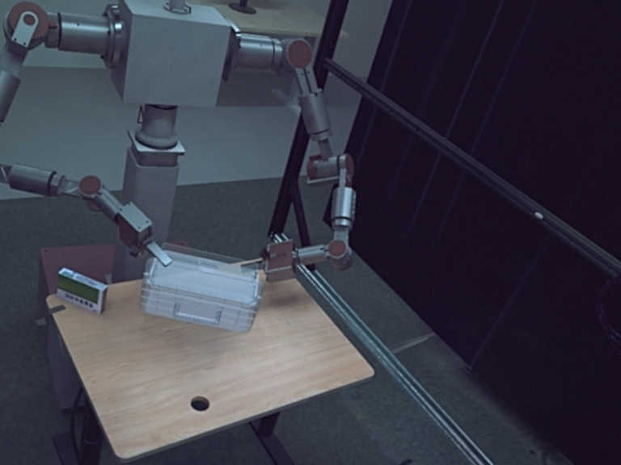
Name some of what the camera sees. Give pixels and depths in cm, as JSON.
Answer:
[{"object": "clear plastic storage box", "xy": [185, 278], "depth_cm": 167.0}]

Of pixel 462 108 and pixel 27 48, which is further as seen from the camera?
pixel 462 108

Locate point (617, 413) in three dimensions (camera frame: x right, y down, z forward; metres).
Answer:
(1.171, 0.693, 2.468)

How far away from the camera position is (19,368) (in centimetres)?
236.5

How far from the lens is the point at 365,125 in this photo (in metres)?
3.45

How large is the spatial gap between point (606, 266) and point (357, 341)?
50.01 inches

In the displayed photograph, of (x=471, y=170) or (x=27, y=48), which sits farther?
(x=471, y=170)

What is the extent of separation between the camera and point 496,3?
2710mm

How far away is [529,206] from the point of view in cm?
219.2

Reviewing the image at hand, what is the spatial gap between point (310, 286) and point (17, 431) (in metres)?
1.52

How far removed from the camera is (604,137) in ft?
7.85

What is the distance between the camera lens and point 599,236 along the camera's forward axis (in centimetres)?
243.7

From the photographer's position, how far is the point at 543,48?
254.6cm

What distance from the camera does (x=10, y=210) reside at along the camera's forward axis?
3.13 metres

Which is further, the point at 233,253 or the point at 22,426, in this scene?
the point at 233,253

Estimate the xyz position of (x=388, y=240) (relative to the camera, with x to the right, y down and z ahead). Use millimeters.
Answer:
(408, 40, 3383)

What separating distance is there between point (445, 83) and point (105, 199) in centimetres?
179.0

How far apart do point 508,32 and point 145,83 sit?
157.0 centimetres
